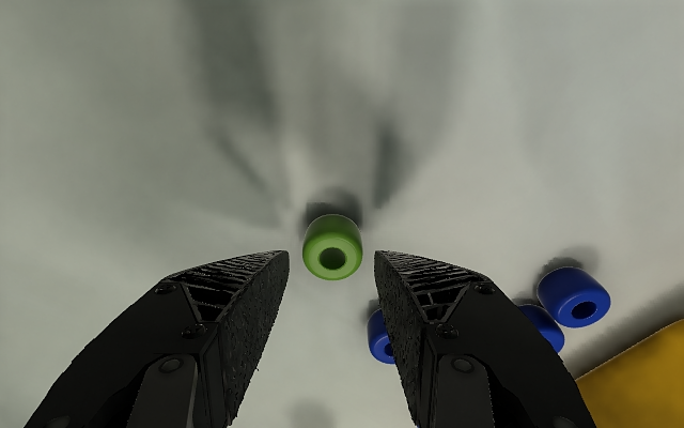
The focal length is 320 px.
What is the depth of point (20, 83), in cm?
12.5
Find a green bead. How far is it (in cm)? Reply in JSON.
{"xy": [327, 244], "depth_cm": 13.8}
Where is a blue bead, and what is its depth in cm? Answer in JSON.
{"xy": [581, 309], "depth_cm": 16.4}
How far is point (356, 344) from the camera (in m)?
0.196
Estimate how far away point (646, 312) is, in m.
0.186
